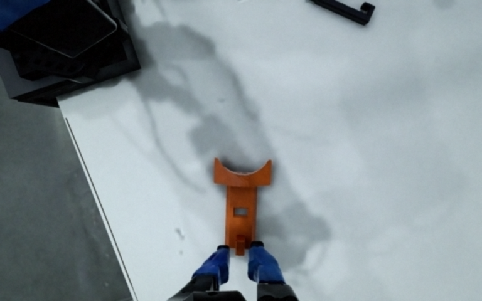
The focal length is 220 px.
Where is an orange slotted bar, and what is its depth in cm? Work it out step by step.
Position in the image: (244, 190)
Endpoints: (239, 255), (242, 172)
Apparent size = sqrt((242 - 239)^2 + (255 - 172)^2) = 83 px
True size: about 7.3 cm
Depth = focal length * true size / apparent size = 220 * 7.3 / 83 = 19.3 cm
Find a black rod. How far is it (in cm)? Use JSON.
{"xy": [360, 17], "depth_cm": 18.7}
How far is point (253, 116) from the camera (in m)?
0.20
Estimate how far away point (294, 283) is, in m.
0.21
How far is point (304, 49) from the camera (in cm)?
19.6
